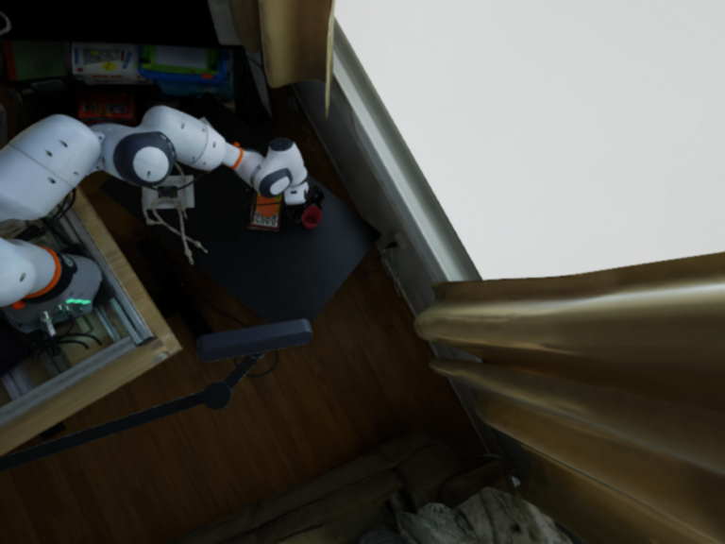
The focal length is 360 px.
lens-to-puzzle box near (67, 48) distance (cm):
147.0
Distance (the puzzle box near (67, 48), point (112, 332)) (cm):
131.4
distant one of point (288, 25), point (715, 413):
point (288, 25)
